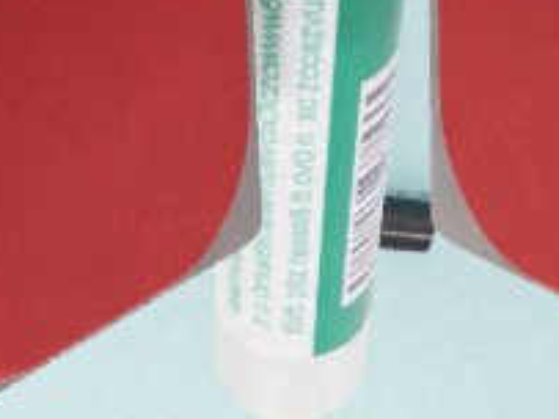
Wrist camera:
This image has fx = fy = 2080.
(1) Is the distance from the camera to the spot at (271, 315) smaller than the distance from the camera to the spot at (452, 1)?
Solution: No
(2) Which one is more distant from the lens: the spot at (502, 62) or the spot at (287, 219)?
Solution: spot at (287, 219)
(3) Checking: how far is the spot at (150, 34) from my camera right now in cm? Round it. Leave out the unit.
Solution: 11
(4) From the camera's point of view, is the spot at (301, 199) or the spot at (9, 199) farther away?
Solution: spot at (301, 199)
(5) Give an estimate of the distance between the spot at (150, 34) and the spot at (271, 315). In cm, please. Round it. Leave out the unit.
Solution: 6
